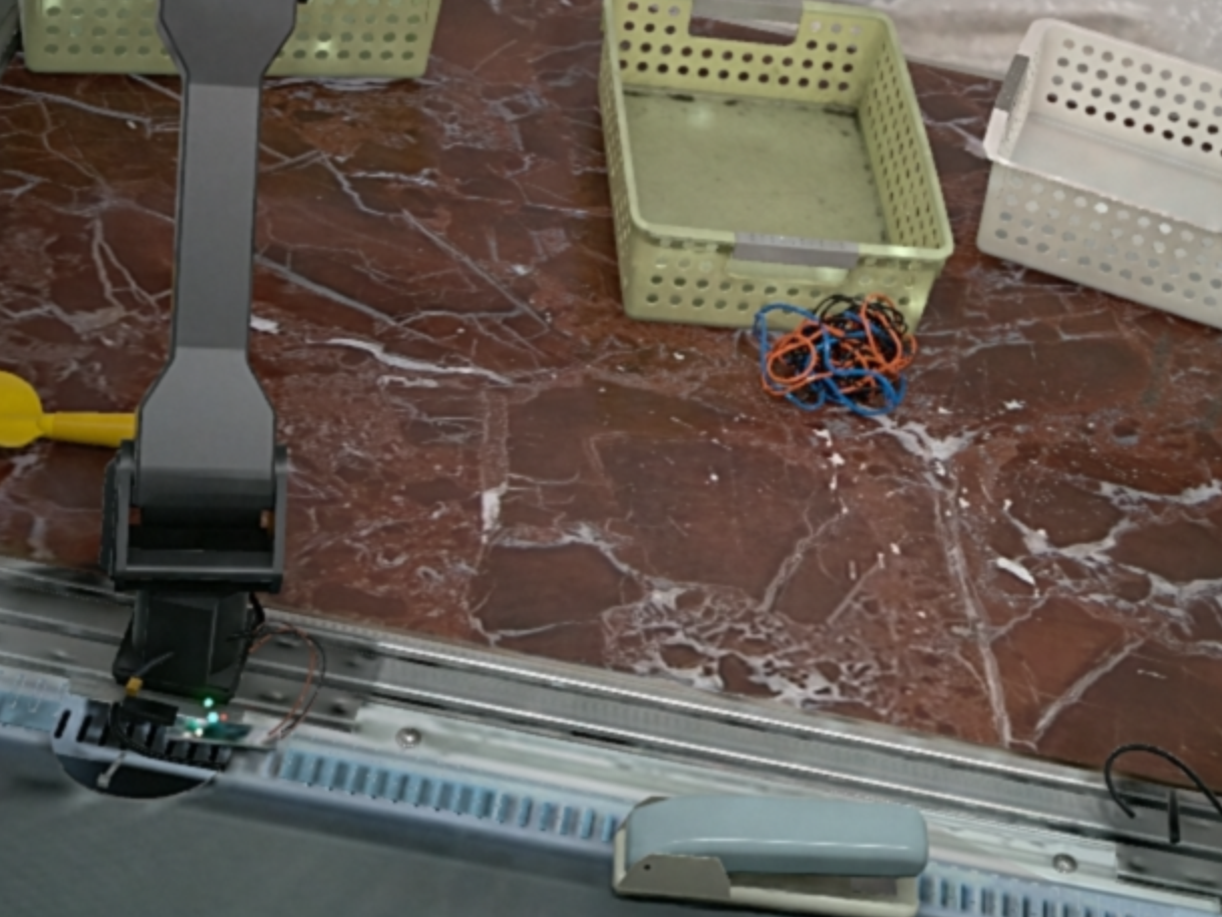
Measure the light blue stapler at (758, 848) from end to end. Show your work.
True size ≈ 15.8 cm
Endpoints: (616, 833), (926, 866)
Apparent size = √((926 − 616)² + (866 − 833)²) = 312 px
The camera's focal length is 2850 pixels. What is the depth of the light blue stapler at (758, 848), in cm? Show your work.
Distance from the camera = focal length × true size / apparent size = 2850 × 15.8 / 312 = 144.3 cm
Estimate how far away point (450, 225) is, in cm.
185.8
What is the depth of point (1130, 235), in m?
1.914
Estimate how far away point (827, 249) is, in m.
1.780
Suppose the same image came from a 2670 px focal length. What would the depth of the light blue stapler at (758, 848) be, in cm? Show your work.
Distance from the camera = focal length × true size / apparent size = 2670 × 15.8 / 312 = 135.2 cm
